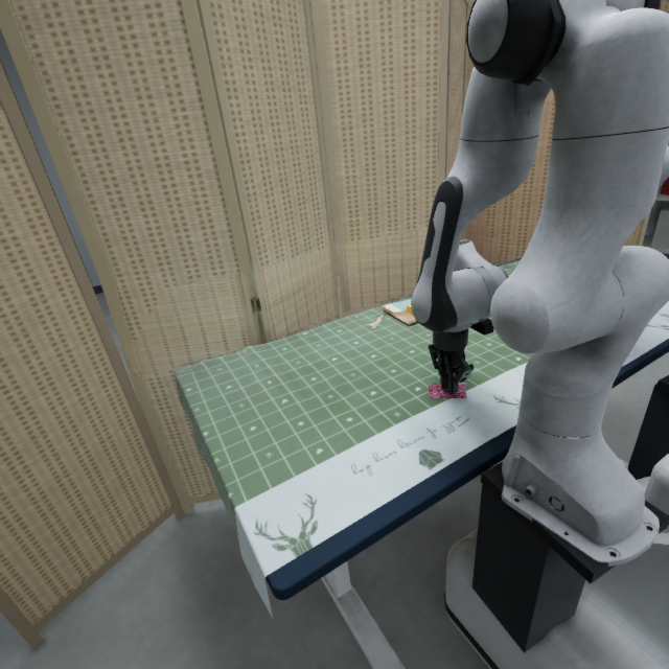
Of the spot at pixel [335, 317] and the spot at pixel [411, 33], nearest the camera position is the spot at pixel [411, 33].
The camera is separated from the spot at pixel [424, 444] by 79 cm.
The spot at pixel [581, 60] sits 40 cm from the camera.
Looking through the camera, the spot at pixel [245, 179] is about 110 cm away.
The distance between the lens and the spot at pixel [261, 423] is 90 cm.
